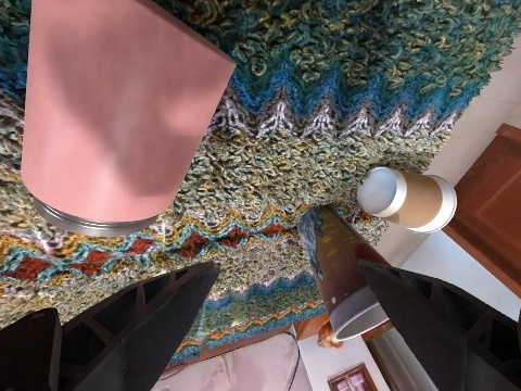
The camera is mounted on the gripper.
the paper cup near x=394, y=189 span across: 0.060 metres.
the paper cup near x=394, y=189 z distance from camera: 0.214 metres.
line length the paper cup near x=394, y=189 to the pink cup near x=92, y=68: 0.229 metres.
